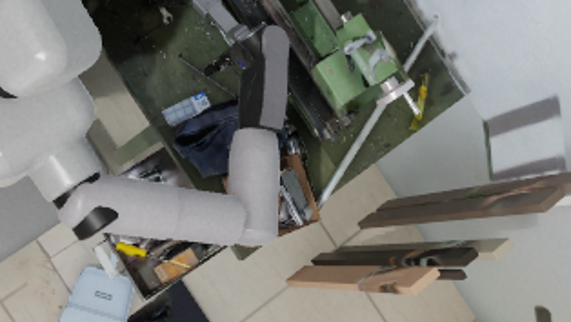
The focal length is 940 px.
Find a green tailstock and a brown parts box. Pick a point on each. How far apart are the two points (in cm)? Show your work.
Green tailstock: pixel (348, 70), depth ≈ 184.2 cm
Brown parts box: pixel (299, 170), depth ≈ 194.8 cm
Difference in the image plane ≈ 22.6 cm
Depth difference = 194.8 - 184.2 = 10.6 cm
Distance = √(difference in the image plane² + depth difference²) = √(22.6² + 10.6²) = 25.0 cm
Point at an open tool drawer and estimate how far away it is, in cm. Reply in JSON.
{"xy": [144, 288], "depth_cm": 201.4}
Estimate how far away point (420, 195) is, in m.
2.69
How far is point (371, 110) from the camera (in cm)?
208.5
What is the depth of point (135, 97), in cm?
194.1
